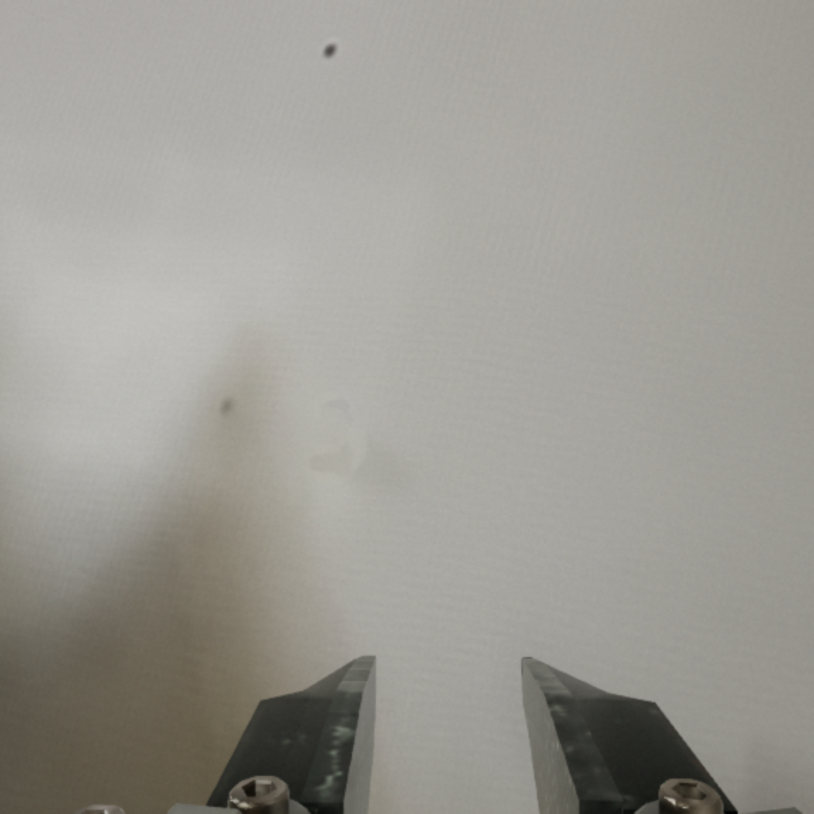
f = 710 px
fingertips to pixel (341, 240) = Left 3.3 centimetres, then up 10.9 centimetres, then forward 12.3 centimetres
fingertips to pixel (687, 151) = Right 9.0 centimetres, then up 14.1 centimetres, then forward 12.1 centimetres
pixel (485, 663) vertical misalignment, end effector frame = Down 2.1 centimetres
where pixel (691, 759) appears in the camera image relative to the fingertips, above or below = Below
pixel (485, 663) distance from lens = 19.5 centimetres
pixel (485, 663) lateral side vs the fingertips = Right
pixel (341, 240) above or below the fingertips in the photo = Above
